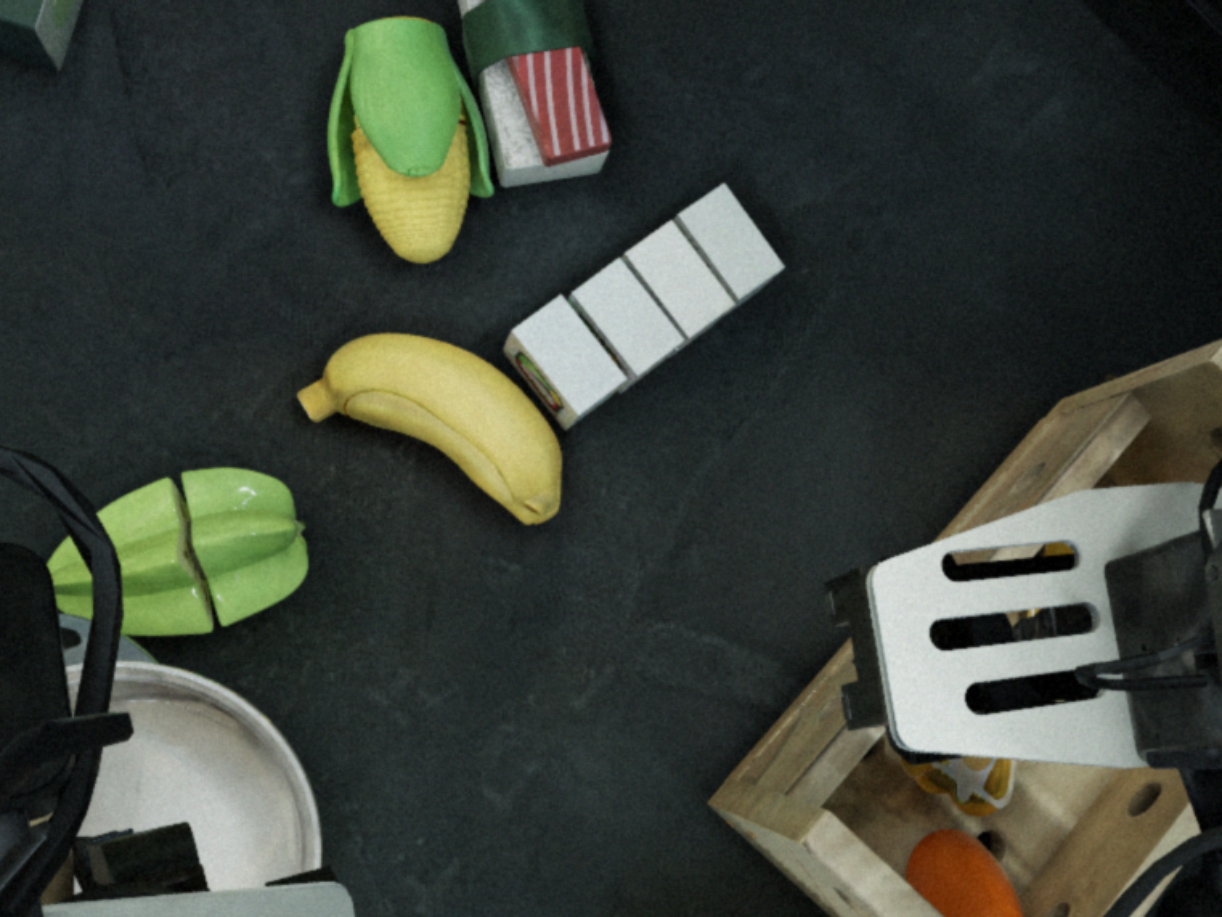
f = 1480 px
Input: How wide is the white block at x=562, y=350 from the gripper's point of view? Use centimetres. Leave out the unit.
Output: 3.6
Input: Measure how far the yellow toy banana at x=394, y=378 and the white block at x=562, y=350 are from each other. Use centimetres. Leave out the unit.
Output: 5.4
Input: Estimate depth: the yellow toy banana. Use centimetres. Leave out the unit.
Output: 47.3
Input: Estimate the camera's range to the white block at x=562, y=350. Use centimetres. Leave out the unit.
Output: 48.3
